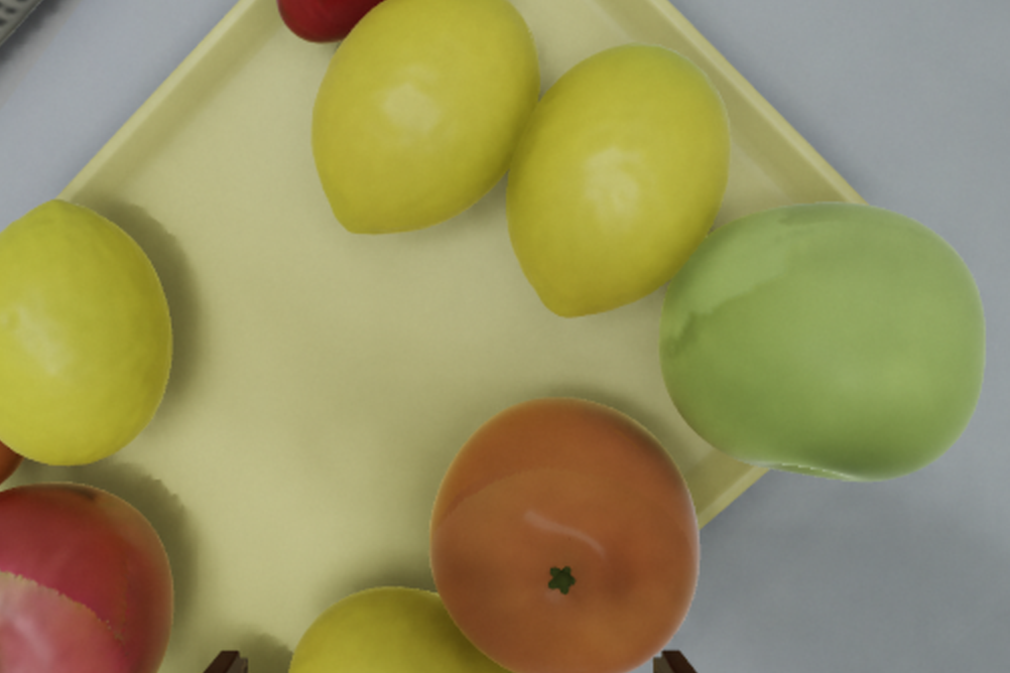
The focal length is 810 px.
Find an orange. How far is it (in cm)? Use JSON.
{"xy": [525, 563], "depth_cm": 20.3}
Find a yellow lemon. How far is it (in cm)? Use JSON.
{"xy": [654, 121], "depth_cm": 20.0}
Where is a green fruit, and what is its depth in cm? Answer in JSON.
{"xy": [843, 387], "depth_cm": 17.8}
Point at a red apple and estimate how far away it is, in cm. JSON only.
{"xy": [51, 605], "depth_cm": 21.9}
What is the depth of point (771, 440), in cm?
19.0
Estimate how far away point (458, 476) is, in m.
0.22
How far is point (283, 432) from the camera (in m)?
0.27
